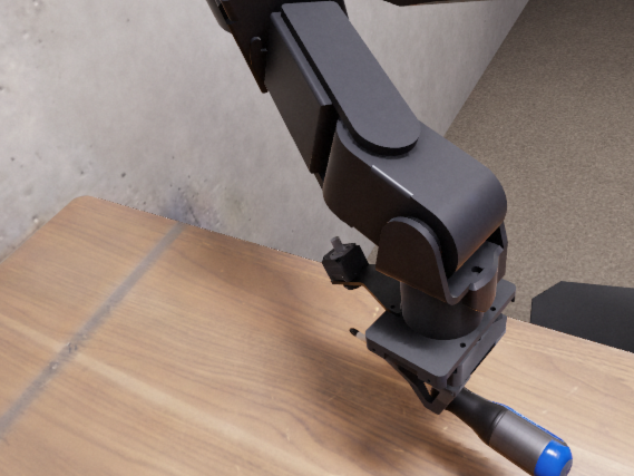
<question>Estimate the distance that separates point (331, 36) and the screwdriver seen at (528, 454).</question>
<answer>31.5 centimetres</answer>
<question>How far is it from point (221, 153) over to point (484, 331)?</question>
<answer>85.3 centimetres</answer>
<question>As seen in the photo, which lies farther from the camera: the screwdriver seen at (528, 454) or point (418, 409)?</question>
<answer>point (418, 409)</answer>
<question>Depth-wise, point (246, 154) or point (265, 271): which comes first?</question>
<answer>point (265, 271)</answer>
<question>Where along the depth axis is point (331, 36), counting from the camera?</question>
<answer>37.9 centimetres</answer>
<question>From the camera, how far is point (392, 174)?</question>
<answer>31.9 centimetres</answer>
